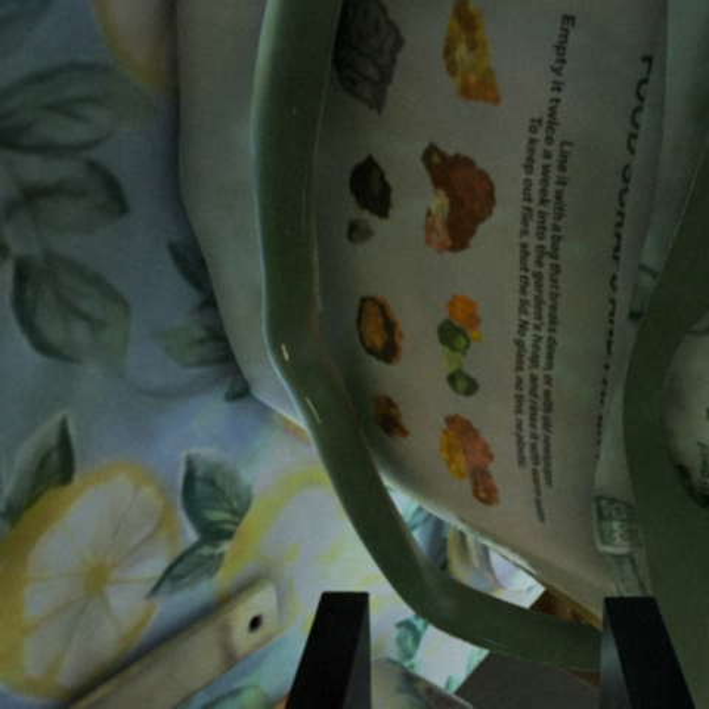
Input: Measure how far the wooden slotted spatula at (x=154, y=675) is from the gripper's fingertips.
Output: 23.7 cm
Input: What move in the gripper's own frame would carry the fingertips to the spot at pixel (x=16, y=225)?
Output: Left: 12.4 cm, up: 4.7 cm, forward: 13.0 cm
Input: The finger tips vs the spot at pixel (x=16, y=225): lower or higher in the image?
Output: Lower
